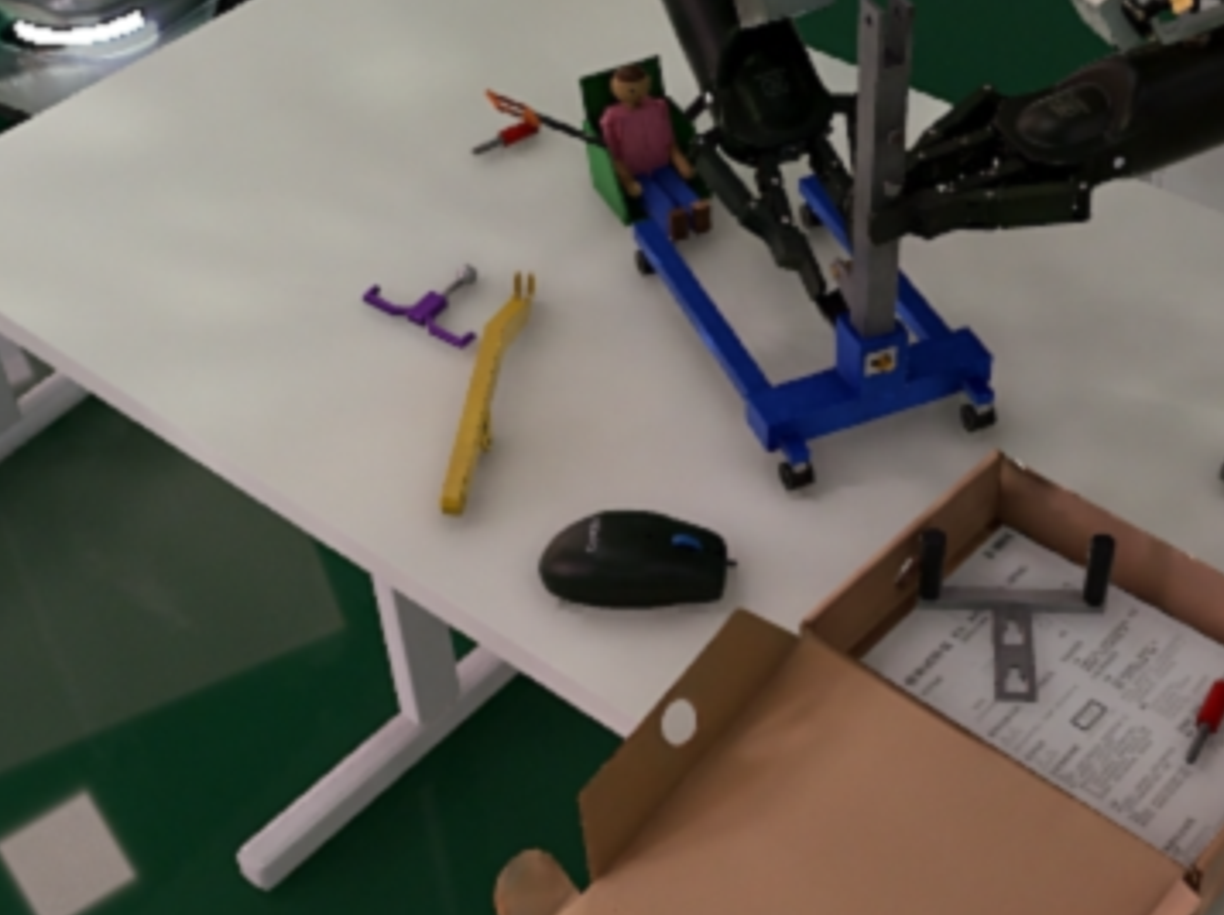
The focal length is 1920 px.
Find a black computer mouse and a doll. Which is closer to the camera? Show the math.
Black computer mouse: pixel (680, 553), depth: about 108.1 cm
Doll: pixel (666, 197), depth: about 134.7 cm
Comparison: 108.1 < 134.7
Closer to the camera: black computer mouse
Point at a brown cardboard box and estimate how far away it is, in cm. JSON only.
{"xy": [855, 851], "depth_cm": 92.8}
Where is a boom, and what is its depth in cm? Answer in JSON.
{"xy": [495, 337], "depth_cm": 120.3}
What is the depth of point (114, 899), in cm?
185.4
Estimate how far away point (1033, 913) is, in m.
0.894
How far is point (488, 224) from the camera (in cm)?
136.0
